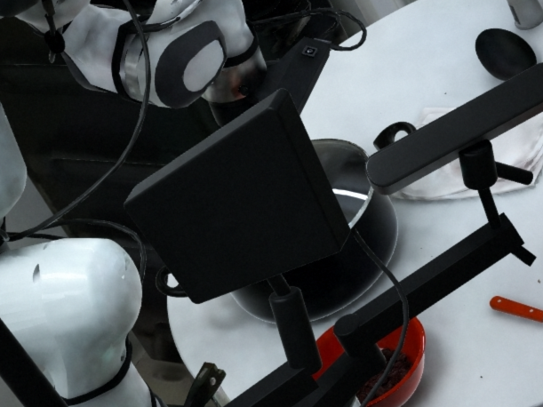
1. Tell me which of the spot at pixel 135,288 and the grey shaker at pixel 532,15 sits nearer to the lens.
The spot at pixel 135,288
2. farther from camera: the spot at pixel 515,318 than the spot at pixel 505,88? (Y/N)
Y
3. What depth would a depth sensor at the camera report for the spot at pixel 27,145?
3.23 m
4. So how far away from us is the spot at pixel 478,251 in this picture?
1.55 m
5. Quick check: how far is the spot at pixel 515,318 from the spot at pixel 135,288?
0.61 m
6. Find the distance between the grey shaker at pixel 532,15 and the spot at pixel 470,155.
1.17 m
